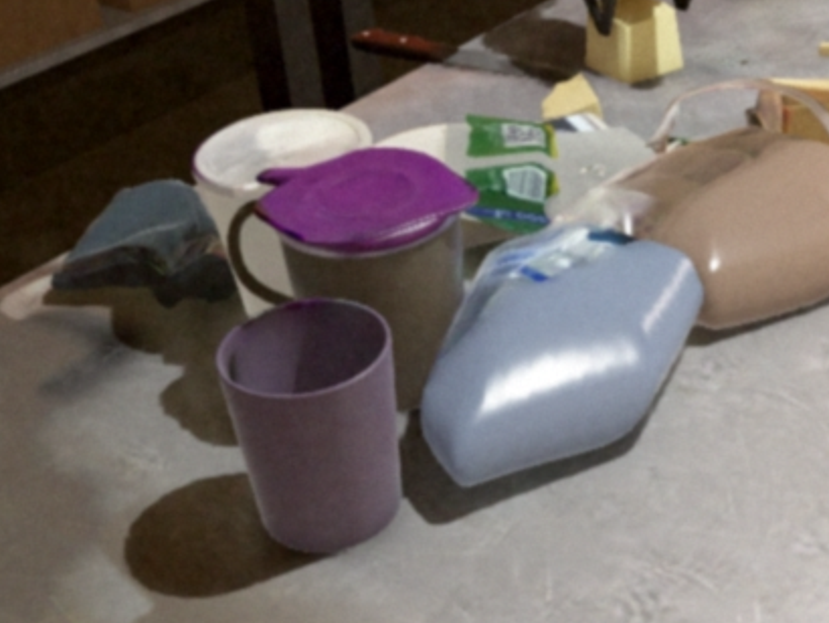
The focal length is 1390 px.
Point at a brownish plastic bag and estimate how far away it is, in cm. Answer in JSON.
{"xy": [741, 231], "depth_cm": 89.8}
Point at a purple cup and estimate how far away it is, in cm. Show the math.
Location: (332, 409)
Opposite edges: (300, 301), (317, 551)
Size in the image = sqrt((317 - 300)^2 + (551 - 301)^2) = 251 px
Actual size: about 13.7 cm
Depth = focal length * actual size / size in the image = 1390 * 13.7 / 251 = 75.9 cm
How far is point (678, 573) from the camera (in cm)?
71.7
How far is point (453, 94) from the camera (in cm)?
127.9
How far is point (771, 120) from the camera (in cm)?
111.6
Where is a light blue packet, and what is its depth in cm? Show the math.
Location: (536, 393)
Opposite edges: (457, 311), (647, 406)
Size in the image = sqrt((647 - 457)^2 + (406 - 311)^2) = 212 px
Actual size: about 12.7 cm
Depth = focal length * actual size / size in the image = 1390 * 12.7 / 212 = 83.3 cm
